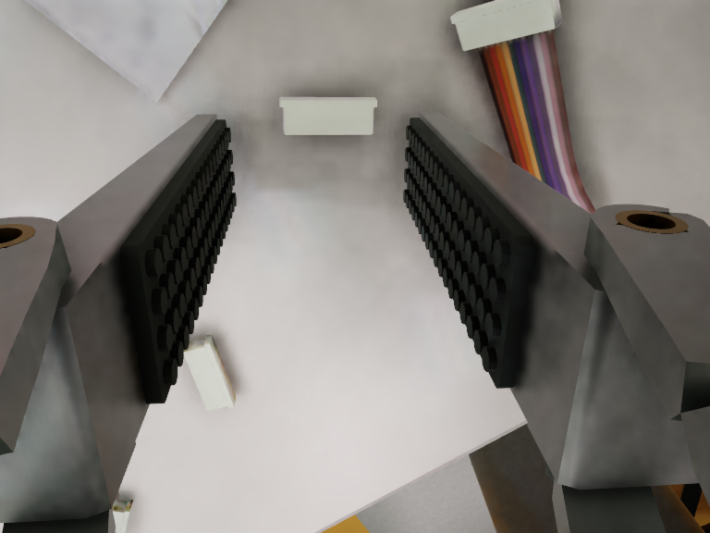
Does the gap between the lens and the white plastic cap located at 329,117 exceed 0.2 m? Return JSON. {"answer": false}
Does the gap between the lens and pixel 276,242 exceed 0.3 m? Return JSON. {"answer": false}
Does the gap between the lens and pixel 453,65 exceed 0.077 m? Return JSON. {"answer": true}
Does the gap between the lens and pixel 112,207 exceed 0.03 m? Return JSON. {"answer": true}
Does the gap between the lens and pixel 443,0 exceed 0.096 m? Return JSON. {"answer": true}
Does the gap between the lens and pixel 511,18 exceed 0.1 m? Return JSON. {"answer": true}
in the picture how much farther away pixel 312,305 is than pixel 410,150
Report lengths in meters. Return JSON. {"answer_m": 0.031}
